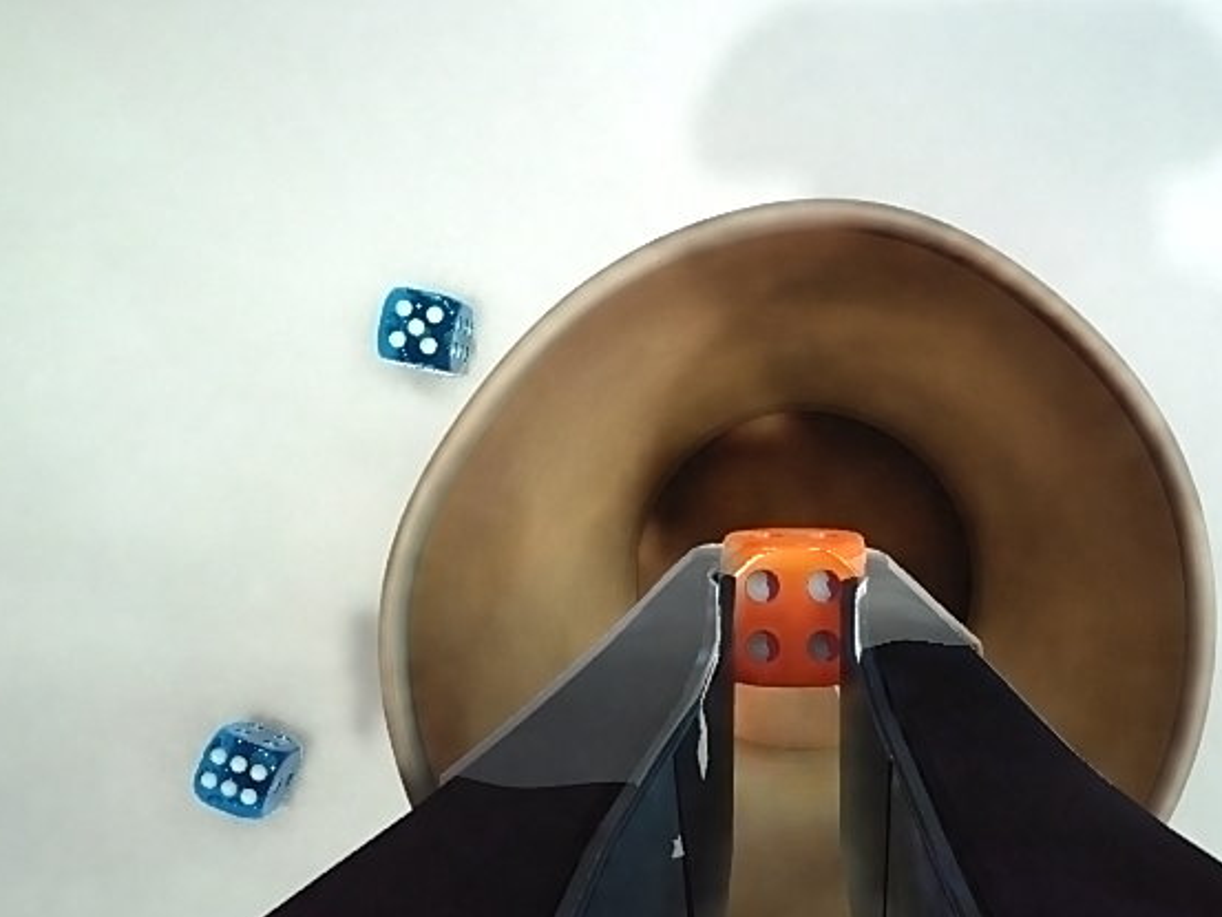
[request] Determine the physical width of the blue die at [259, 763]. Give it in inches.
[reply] ~0.6 in
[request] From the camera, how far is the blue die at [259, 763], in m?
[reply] ~0.201 m
